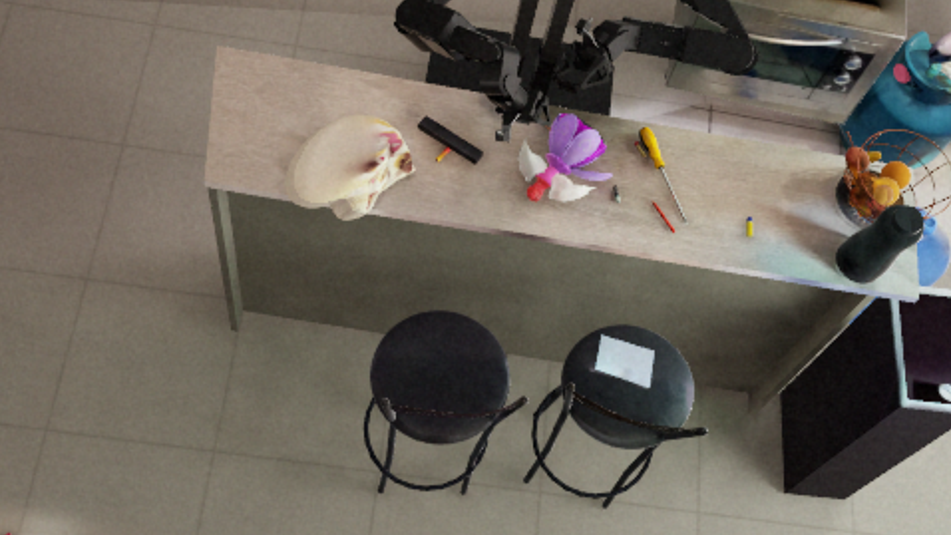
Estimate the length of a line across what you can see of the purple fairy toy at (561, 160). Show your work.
True size ~ 17.7 cm
Endpoints: (537, 177), (600, 135)
Size in pixels = sqrt((600 - 537)**2 + (177 - 135)**2) = 76 px
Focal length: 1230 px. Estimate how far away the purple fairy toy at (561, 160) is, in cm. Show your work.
Depth = focal length * true size / size in pixels = 1230 * 17.7 / 76 = 286.5 cm
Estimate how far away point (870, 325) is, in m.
3.24
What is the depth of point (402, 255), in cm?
329.7
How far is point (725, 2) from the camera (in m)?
2.92
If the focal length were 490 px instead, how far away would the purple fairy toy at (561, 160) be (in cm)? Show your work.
Depth = focal length * true size / size in pixels = 490 * 17.7 / 76 = 114.1 cm
